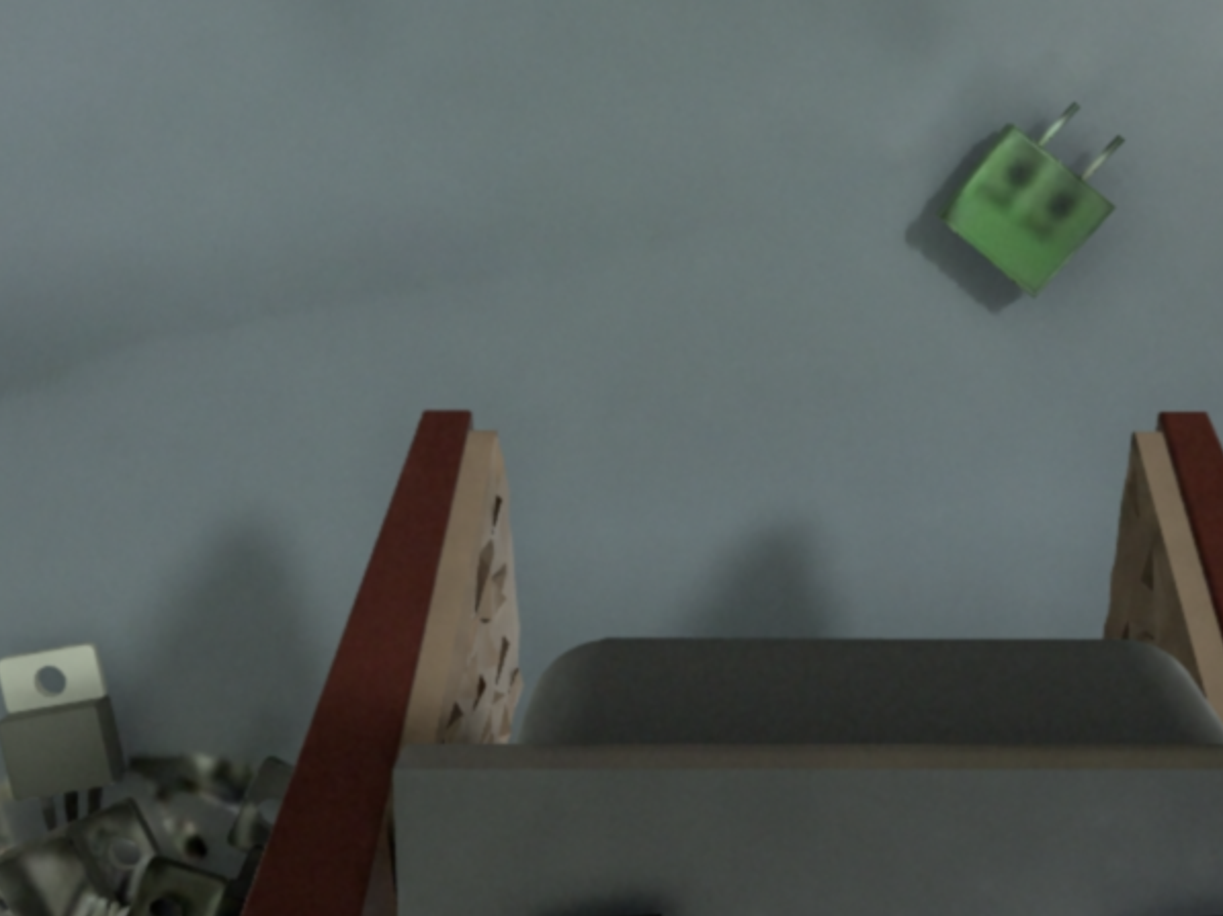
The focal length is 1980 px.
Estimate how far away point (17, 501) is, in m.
0.20
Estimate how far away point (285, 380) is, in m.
0.20
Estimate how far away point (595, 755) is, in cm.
5.4
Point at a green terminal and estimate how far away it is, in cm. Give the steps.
Location: (1039, 193)
Edge pixels: (989, 143), (1093, 232)
Apparent size = sqrt((1093 - 989)^2 + (232 - 143)^2) = 137 px
Actual size ≈ 1.3 cm
Depth = focal length * actual size / apparent size = 1980 * 1.3 / 137 = 18.8 cm
